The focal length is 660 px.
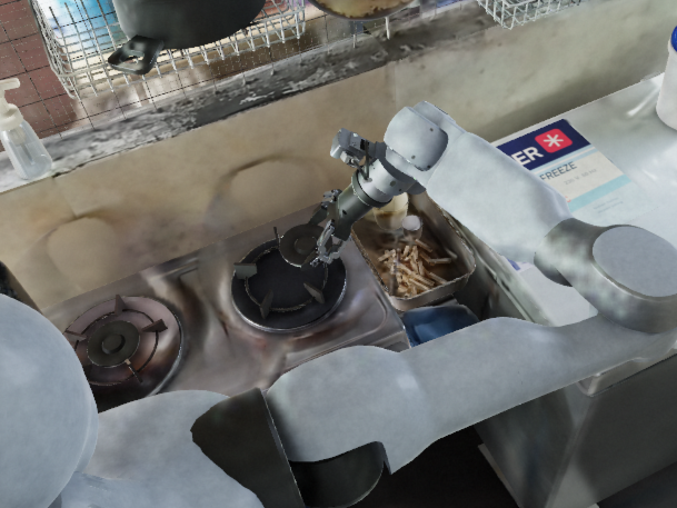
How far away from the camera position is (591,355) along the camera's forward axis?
0.651m

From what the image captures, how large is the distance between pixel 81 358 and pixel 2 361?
2.708 feet

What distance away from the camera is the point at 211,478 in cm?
55.1

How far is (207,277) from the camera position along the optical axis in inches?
47.97

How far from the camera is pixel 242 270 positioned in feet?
3.839

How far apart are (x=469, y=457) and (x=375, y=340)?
0.887m

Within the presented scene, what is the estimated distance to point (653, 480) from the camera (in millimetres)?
1745

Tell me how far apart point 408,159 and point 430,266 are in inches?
19.06

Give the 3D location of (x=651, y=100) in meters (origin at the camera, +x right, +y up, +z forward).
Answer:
(0.667, 0.327, 1.415)

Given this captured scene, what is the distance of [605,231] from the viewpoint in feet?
2.235

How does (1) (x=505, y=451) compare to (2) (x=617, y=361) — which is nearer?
(2) (x=617, y=361)

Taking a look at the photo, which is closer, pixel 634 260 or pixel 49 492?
pixel 49 492

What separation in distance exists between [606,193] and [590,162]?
87 millimetres

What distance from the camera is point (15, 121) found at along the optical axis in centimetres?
100.0

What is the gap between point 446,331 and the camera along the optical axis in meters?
1.205

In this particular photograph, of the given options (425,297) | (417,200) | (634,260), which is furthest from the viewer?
(417,200)

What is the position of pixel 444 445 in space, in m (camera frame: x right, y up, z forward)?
(0.291, -0.527, 1.853)
